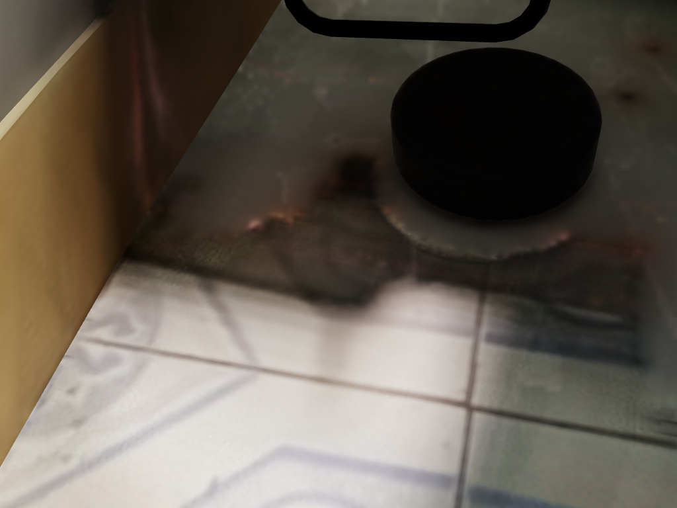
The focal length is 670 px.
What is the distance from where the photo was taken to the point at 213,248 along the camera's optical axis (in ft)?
1.701

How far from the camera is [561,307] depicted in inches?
17.87

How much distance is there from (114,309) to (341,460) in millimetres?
205

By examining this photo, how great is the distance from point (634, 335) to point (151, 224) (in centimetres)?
36.6

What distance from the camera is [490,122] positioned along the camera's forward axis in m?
0.493

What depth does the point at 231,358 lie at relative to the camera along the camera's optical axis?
0.451m

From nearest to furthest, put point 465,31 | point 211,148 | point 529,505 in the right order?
1. point 529,505
2. point 211,148
3. point 465,31

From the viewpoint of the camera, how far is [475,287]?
0.472 metres

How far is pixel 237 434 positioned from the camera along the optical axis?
41.4 cm

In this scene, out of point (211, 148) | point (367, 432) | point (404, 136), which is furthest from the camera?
point (211, 148)

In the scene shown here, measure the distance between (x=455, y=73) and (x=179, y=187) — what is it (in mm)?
246

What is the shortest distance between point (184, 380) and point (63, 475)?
0.090 m

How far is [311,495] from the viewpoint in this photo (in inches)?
15.17

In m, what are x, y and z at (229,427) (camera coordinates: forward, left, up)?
(0.418, 0.068, -0.108)

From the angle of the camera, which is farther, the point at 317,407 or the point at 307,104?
the point at 307,104

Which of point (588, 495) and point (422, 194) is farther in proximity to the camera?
point (422, 194)

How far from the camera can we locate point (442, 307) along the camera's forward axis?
46.3cm

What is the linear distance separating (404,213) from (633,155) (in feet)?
0.637

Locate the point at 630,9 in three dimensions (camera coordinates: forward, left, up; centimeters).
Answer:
(68.3, -29.7, 24.8)

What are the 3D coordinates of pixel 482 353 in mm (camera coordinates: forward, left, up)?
(436, -94, -65)

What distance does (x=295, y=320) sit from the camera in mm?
467

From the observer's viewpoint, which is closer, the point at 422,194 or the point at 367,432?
the point at 367,432

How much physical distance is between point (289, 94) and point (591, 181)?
286 millimetres
